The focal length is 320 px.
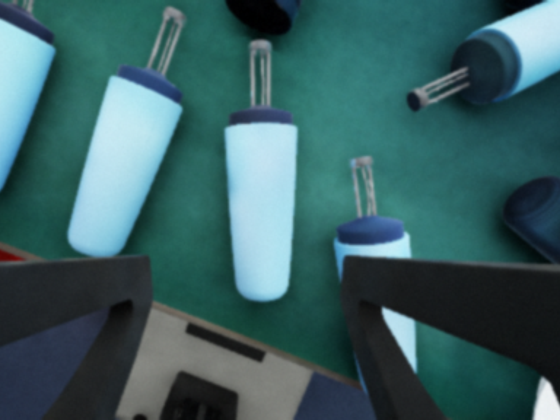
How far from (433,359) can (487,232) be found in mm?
79

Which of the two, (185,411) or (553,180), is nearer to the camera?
(553,180)

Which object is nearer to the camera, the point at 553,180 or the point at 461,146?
the point at 553,180

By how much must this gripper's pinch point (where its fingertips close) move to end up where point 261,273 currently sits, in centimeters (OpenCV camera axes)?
(0.0, 1.1, 6.3)

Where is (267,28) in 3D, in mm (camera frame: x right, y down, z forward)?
(-7, -99, 173)

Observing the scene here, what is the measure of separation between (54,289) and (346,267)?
0.067 metres

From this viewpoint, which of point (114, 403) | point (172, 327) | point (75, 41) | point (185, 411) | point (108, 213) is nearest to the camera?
point (114, 403)

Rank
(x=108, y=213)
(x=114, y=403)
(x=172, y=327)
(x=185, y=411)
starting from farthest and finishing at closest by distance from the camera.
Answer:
(x=172, y=327) → (x=185, y=411) → (x=108, y=213) → (x=114, y=403)

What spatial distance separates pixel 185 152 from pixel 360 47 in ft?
0.371

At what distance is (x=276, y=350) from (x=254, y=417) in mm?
730

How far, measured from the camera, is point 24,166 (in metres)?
0.168

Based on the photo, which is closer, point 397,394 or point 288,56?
point 397,394

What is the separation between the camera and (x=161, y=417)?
2.211 ft

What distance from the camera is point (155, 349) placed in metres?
0.747

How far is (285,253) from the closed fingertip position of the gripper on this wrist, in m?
0.069

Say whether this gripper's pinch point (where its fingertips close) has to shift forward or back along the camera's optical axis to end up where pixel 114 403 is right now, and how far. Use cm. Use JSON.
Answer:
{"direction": "back", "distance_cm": 2.6}

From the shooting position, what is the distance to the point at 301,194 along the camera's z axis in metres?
0.182

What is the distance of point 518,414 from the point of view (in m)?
0.201

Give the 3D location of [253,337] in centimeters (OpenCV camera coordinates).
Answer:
(-1.6, 7.4, 18.5)

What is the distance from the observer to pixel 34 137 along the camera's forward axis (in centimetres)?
16.8

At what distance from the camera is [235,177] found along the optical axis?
0.150 metres

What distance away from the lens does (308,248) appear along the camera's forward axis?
18.5cm

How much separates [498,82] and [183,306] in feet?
0.643

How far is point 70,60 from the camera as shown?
167mm

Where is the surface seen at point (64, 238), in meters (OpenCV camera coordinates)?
(-0.124, 0.016, 0.172)

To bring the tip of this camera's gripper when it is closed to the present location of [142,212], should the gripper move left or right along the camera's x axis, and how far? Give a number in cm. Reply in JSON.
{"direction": "left", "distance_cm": 6.9}

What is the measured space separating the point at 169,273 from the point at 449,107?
183 mm
